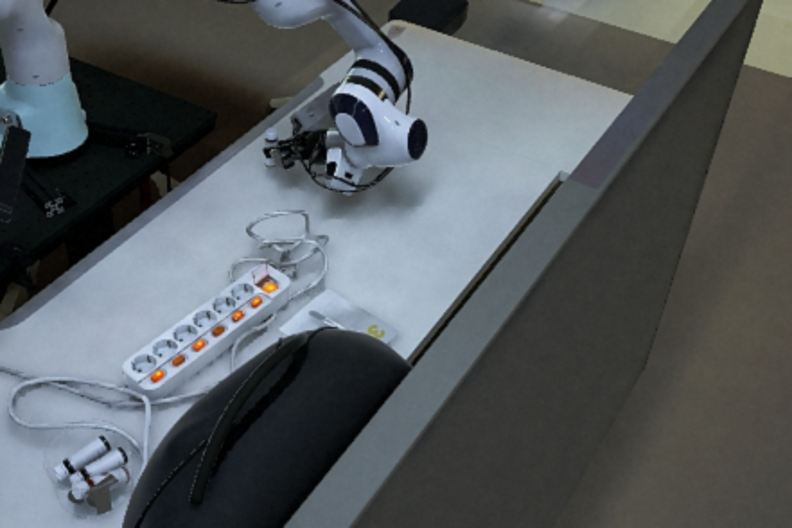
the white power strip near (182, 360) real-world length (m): 0.3
